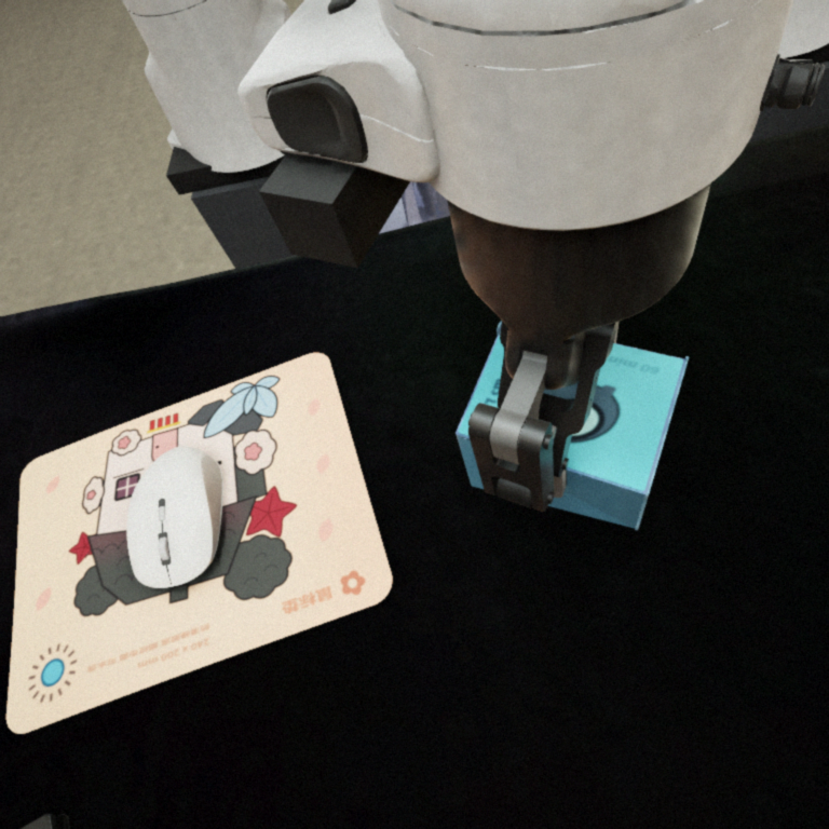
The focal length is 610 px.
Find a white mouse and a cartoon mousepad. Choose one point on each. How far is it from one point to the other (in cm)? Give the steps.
White mouse: at (170, 486), depth ≈ 41.3 cm
Cartoon mousepad: at (276, 583), depth ≈ 39.5 cm
Difference in the image plane ≈ 9.7 cm
Depth difference = 41.3 - 39.5 = 1.8 cm
Straight-line distance = √(difference in the image plane² + depth difference²) = √(9.7² + 1.8²) = 9.9 cm
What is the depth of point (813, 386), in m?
0.390
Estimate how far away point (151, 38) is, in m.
0.520
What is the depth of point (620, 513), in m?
0.296
